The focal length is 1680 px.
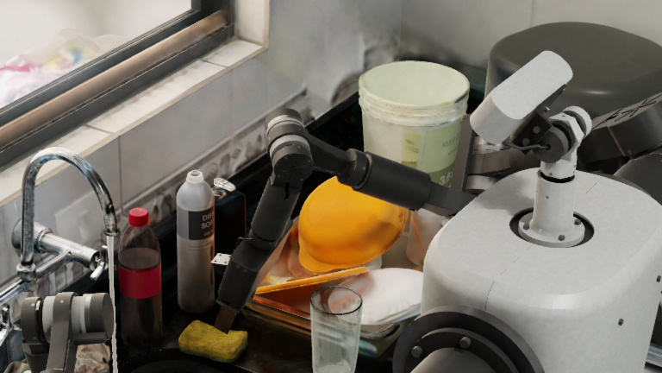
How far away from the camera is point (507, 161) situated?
242.6 cm

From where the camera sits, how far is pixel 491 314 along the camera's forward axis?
1691mm

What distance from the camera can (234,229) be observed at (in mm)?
2663

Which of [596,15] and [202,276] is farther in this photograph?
[596,15]

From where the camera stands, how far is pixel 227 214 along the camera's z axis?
263.9 cm

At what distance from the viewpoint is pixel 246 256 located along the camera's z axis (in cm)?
236.0

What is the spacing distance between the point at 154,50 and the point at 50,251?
0.48 m

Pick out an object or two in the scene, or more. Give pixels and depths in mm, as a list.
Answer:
- detergent bottle (202, 252): 2576 mm
- curved spout (109, 208): 2116 mm
- drinking glass (332, 329): 2412 mm

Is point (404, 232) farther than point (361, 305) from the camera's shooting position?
Yes

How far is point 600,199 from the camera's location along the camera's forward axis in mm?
1874

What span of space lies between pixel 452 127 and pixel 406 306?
508 mm

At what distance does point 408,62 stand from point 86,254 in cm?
91.4

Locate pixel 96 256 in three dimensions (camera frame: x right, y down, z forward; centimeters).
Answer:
(-32.6, 9.7, 232.5)

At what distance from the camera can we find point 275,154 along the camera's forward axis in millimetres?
2307

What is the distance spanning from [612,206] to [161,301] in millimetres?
897

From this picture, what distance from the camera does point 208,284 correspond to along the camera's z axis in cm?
261.0

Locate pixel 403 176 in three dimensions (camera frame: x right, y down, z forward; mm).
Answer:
(104, -14, 2401)

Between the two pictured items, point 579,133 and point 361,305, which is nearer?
point 579,133
